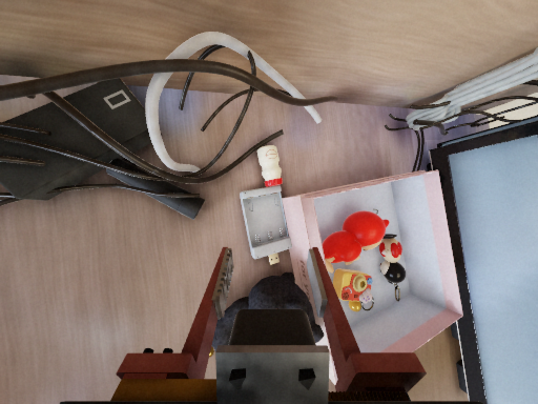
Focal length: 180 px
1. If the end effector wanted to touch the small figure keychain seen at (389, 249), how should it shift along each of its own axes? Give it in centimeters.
Move the gripper 16.7 cm right, 7.9 cm down and 8.8 cm forward.
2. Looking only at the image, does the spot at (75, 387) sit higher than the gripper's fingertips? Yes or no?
No.
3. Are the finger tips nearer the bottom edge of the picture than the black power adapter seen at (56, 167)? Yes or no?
Yes.
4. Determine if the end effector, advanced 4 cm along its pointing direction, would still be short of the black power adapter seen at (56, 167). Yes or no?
no
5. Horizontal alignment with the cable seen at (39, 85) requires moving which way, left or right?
Left, I think.
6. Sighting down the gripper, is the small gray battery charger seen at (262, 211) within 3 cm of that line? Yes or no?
yes
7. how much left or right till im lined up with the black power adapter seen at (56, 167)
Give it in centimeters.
Looks like 15.9 cm left.
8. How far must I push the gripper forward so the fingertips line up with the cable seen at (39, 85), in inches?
Close to 0.3 in.
